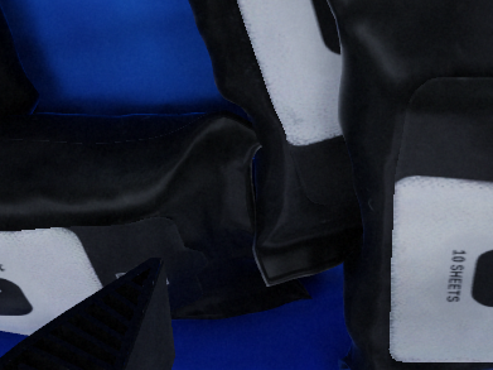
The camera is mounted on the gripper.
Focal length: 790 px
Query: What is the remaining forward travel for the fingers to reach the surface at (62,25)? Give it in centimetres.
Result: 5.0 centimetres.
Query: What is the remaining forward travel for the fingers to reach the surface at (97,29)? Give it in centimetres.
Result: 4.9 centimetres.
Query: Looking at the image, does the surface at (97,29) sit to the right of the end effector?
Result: no
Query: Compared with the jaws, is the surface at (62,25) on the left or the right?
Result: The answer is left.
